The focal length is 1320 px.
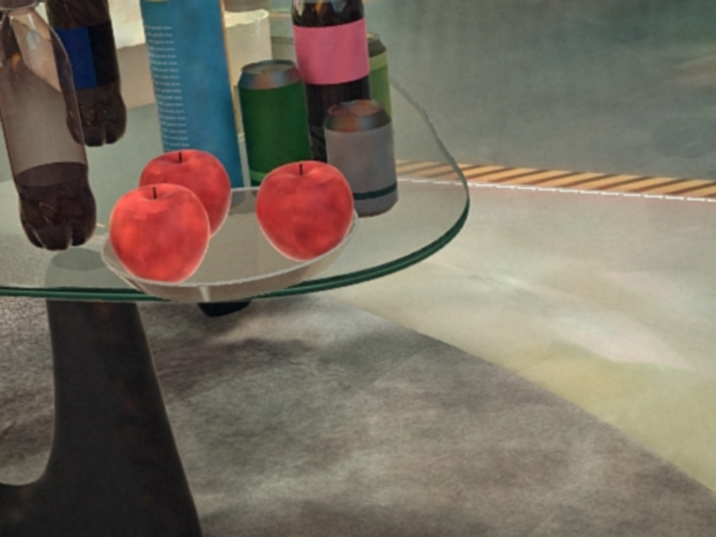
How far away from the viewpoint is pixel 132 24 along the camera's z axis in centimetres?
182.5

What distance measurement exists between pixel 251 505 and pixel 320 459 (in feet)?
0.369

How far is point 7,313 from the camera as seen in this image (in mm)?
1955

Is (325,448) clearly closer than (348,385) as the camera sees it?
Yes

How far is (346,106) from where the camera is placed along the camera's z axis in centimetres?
112.5

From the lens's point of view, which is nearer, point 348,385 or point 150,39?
point 150,39

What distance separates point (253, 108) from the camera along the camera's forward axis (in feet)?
3.711

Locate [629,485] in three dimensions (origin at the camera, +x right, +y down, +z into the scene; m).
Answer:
(0.290, 0.232, 1.405)

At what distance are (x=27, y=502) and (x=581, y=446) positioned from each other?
0.608m

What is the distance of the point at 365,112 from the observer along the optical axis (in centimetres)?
109.8

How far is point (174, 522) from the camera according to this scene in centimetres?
117.1

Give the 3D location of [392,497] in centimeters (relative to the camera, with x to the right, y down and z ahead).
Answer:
(3.7, 24.7, 142.3)

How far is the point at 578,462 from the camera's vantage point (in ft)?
4.777

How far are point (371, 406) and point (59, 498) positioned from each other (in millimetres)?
470

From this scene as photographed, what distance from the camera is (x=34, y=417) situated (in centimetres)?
165.5

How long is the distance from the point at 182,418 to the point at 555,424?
1.492 feet

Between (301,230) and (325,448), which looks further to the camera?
(325,448)
